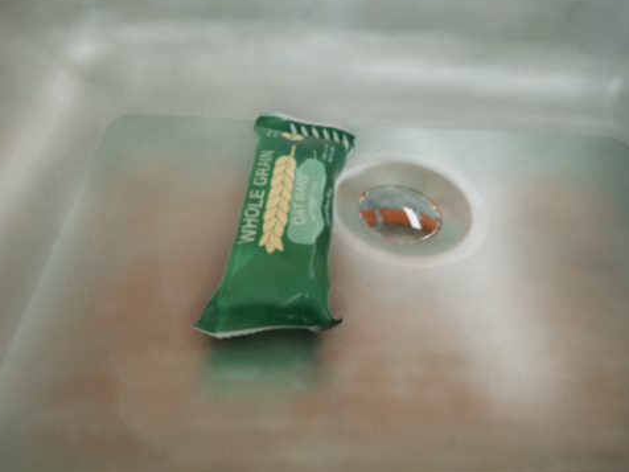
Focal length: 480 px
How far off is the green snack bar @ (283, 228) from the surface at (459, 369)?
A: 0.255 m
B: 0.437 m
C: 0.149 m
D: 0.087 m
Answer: D: 0.087 m
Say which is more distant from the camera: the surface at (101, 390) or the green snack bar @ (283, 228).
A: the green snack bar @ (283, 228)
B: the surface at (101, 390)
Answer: A: the green snack bar @ (283, 228)
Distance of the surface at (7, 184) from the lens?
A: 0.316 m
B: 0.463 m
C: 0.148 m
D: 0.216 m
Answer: D: 0.216 m
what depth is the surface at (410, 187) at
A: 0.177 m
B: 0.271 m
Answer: B: 0.271 m
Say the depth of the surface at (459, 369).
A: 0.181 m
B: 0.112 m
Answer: A: 0.181 m
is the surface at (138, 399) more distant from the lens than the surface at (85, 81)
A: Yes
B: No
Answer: B: No
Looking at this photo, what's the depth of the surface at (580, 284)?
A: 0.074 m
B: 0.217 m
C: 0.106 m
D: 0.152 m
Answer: B: 0.217 m
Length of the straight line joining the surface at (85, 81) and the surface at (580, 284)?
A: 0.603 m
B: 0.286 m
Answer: B: 0.286 m
